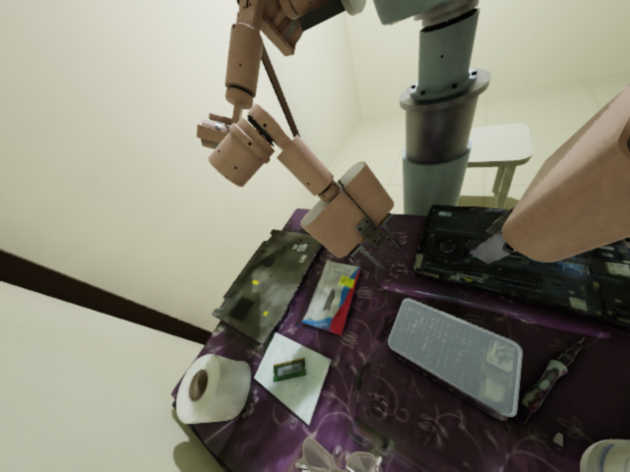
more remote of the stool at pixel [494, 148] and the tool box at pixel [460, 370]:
stool
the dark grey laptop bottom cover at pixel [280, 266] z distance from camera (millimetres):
575
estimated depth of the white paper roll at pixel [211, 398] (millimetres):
318
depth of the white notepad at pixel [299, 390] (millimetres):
365
